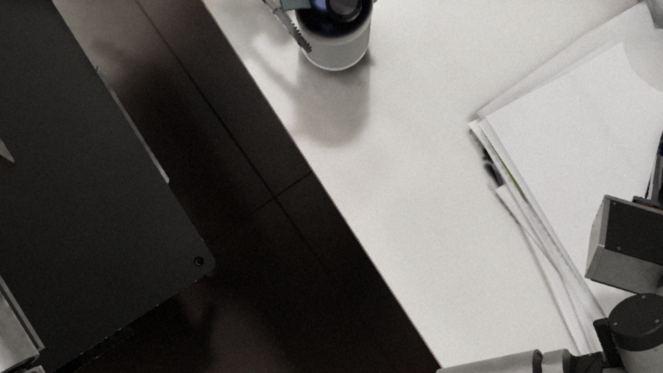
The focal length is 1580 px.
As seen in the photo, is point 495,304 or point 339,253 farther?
point 339,253

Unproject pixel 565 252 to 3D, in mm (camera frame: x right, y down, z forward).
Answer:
(245, 69, 1653)

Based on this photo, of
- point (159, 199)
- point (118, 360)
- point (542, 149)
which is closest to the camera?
point (542, 149)

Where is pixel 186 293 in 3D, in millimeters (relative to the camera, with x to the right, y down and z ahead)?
(-217, 161, 2368)

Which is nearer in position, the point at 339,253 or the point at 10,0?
the point at 10,0

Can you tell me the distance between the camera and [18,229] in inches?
80.43

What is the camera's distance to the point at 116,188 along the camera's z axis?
204.8cm

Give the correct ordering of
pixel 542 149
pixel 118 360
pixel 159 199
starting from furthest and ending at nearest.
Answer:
pixel 118 360, pixel 159 199, pixel 542 149

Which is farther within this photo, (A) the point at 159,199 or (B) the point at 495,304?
(A) the point at 159,199

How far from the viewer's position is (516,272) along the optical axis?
5.502 feet

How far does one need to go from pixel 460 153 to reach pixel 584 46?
17.5 centimetres

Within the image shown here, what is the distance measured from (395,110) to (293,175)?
706 millimetres

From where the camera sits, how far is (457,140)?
1.693 meters

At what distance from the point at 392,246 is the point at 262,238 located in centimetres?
71.7

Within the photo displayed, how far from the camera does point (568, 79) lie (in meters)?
1.673

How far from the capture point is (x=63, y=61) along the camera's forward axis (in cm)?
206.6

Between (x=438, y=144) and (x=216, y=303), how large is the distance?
0.766 meters

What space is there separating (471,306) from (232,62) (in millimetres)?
853

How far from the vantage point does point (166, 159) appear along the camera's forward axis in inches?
94.10

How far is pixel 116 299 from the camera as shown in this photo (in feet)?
6.670

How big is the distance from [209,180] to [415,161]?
0.749 metres

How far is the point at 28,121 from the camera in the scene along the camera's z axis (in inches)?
81.02

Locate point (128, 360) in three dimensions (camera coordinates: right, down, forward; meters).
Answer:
(-0.304, 0.260, 2.357)
